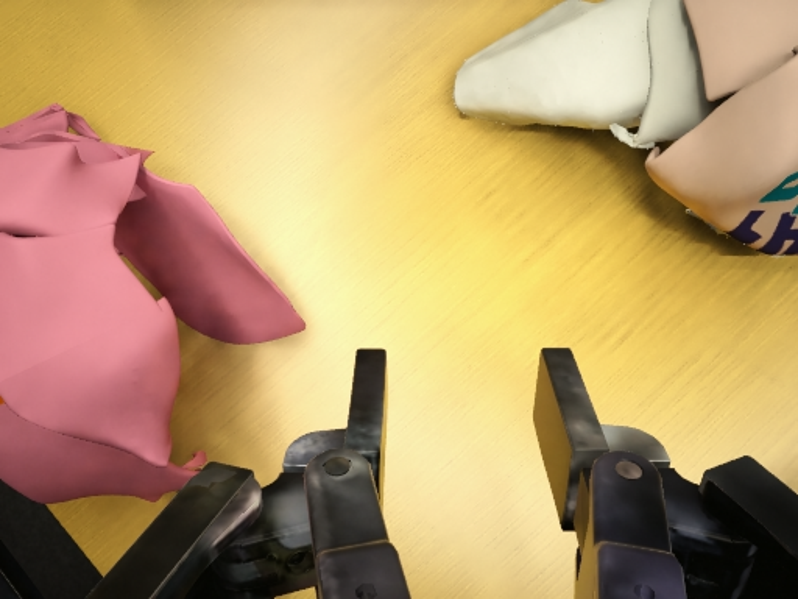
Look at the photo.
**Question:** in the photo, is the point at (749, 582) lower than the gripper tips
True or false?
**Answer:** True.

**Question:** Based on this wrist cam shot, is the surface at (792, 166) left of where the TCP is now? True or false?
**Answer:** False.

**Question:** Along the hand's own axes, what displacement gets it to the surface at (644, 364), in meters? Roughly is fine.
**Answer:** 0.12 m to the right, 0.12 m down and 0.19 m forward.

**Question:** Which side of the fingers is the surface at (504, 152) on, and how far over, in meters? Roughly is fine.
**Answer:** 0.05 m to the right.

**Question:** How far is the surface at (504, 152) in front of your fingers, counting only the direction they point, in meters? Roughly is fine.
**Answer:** 0.26 m.

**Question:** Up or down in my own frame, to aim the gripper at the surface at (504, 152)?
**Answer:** Down.

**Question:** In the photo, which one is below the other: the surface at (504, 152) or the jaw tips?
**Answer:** The jaw tips.

